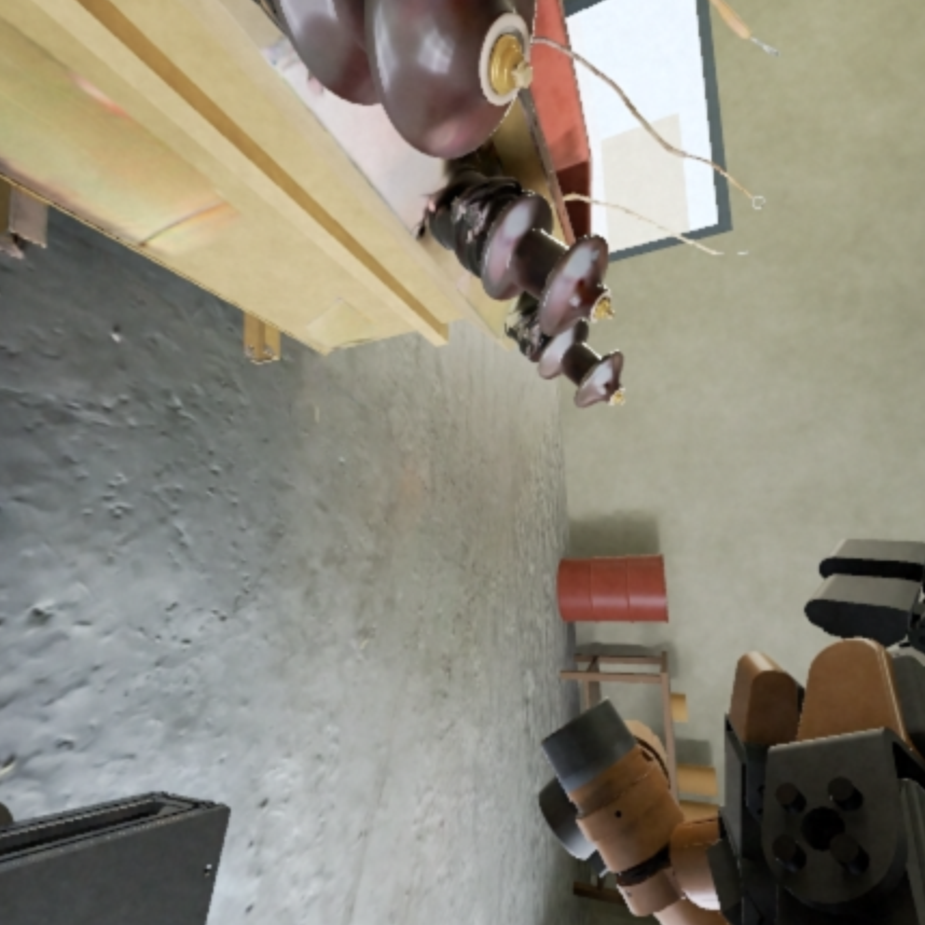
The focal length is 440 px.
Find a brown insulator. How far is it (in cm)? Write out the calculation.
Pixel: (514, 257)
Opposite edges: (487, 226), (599, 302)
Apparent size = sqrt((599 - 487)^2 + (302 - 226)^2) = 135 px
Actual size ≈ 17.2 cm
Distance = focal length * actual size / apparent size = 440 * 17.2 / 135 = 56.1 cm
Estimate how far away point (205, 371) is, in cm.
94.9
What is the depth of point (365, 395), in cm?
146.9
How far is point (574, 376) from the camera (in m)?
0.880
